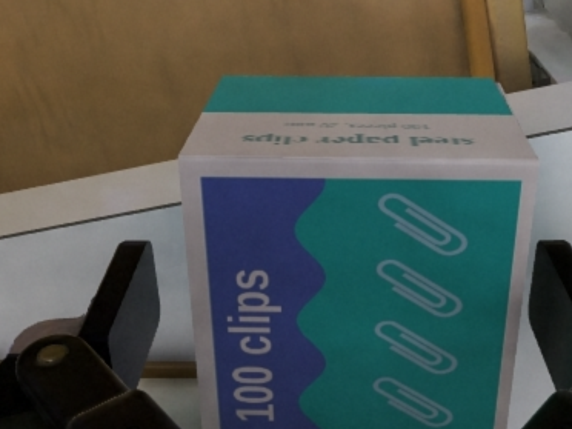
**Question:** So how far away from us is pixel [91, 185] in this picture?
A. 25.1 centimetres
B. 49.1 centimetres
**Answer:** A.

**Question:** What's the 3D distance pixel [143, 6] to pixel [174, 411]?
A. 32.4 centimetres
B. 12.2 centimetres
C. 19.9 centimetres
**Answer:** C.

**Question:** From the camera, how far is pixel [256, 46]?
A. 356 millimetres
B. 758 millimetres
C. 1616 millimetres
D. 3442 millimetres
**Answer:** A.

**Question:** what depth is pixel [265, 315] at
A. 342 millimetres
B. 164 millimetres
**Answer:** B.

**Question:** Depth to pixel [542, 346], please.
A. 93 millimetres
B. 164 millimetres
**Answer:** B.

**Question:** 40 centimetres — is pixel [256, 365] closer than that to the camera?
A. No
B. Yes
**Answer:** B.

